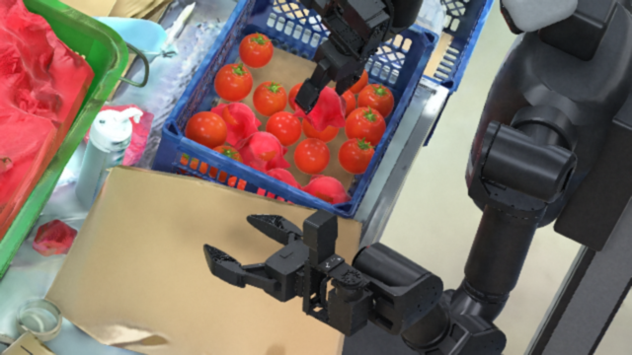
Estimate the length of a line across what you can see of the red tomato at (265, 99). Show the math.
Actual size ≈ 6.0 cm
Endpoints: (253, 105), (285, 91)
Size in pixels = √((285 - 253)² + (105 - 91)²) = 35 px
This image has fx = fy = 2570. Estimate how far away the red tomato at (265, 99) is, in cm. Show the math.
Depth = focal length × actual size / size in pixels = 2570 × 6.0 / 35 = 440.6 cm
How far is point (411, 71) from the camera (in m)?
4.557
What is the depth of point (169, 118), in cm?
418.8
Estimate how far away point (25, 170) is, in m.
3.699
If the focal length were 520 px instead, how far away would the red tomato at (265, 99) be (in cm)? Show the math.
Depth = focal length × actual size / size in pixels = 520 × 6.0 / 35 = 89.1 cm
